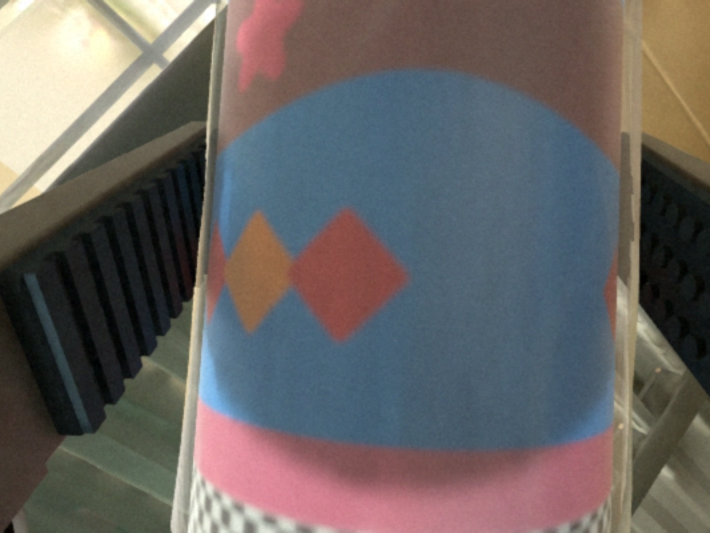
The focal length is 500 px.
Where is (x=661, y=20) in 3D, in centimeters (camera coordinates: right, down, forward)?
(21.2, -17.0, 33.3)

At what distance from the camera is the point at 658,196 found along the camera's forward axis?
0.215 feet

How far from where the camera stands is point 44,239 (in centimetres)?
4.9

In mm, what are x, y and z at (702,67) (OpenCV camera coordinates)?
(251, -144, 346)

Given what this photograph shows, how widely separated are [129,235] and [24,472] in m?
0.025

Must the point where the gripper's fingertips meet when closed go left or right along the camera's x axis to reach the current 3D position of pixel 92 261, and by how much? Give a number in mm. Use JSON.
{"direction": "left", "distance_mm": 38}

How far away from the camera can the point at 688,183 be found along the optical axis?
0.063 m

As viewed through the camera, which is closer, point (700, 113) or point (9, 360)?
point (9, 360)

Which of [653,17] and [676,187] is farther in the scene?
[653,17]

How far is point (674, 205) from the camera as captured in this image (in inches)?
2.43

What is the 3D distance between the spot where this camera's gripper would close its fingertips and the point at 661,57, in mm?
337

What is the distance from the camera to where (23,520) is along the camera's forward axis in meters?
0.050

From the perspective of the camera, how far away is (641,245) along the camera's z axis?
7.0 centimetres

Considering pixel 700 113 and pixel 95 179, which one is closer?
pixel 95 179

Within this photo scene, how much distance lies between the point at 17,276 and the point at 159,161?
0.103ft

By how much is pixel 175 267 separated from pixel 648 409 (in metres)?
0.536

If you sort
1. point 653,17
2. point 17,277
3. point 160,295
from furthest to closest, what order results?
point 653,17, point 160,295, point 17,277

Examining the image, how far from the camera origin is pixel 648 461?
468mm

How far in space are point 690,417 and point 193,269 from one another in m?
0.565

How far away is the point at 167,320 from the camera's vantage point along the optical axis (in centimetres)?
6.8

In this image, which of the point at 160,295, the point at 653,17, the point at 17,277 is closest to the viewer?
the point at 17,277

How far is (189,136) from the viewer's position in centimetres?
8.1

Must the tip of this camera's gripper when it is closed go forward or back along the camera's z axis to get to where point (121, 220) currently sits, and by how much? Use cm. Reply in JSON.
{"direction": "back", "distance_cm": 4.2}

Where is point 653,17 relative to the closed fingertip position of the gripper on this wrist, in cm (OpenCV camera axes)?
(19.4, -15.2, 23.3)

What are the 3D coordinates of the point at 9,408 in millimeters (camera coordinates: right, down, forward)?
(-30, 12, 45)

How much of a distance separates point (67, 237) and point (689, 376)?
0.567 meters

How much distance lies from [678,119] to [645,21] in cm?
7.3
